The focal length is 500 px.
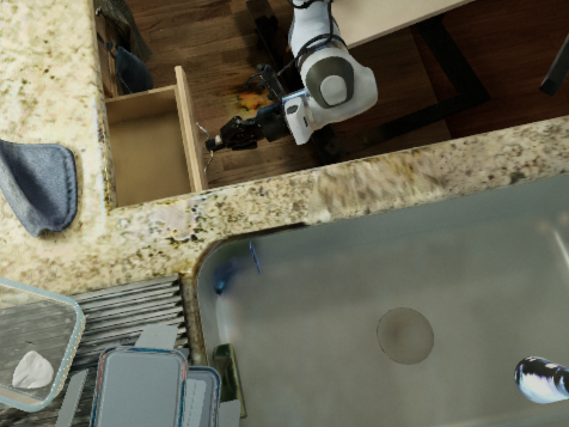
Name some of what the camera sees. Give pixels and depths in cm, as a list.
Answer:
- container lid [148, 398]: 77.2 cm

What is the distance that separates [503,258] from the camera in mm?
1122

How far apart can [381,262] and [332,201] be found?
0.274 metres

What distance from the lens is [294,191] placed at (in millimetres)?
899

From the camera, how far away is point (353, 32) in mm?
1142

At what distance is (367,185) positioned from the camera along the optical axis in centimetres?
90.6

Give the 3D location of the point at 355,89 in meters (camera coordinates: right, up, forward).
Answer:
(0.130, 0.233, 0.951)

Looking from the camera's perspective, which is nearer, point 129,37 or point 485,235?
point 485,235

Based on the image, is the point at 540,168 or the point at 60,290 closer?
the point at 60,290

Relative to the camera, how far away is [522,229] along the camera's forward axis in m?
1.138

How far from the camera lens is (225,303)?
107.0cm

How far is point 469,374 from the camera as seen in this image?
41.65 inches

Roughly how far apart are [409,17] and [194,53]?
1.095 m

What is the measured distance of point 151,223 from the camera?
87.6 cm

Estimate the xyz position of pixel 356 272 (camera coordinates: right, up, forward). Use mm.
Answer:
(148, -121, 1103)

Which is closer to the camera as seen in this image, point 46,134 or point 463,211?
point 46,134

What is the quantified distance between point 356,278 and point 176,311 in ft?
1.405

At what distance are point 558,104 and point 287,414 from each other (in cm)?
159.6
